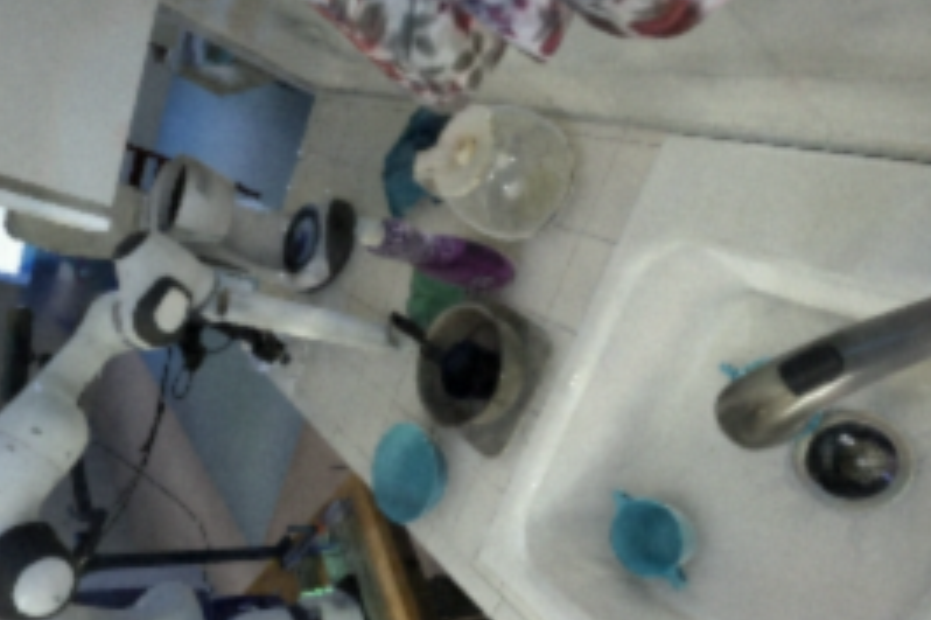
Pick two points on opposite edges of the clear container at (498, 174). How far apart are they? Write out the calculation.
True size ~ 14.7 cm
Edges: (458, 214), (551, 122)
Size in the image = sqrt((551 - 458)**2 + (214 - 122)**2) = 131 px
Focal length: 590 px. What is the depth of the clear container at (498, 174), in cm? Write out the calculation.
Distance from the camera = focal length * true size / size in the image = 590 * 14.7 / 131 = 66.2 cm
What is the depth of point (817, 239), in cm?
52.8
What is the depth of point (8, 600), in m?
0.676
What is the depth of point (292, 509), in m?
2.999
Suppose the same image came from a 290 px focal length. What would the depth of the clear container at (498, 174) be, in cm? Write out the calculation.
Distance from the camera = focal length * true size / size in the image = 290 * 14.7 / 131 = 32.5 cm
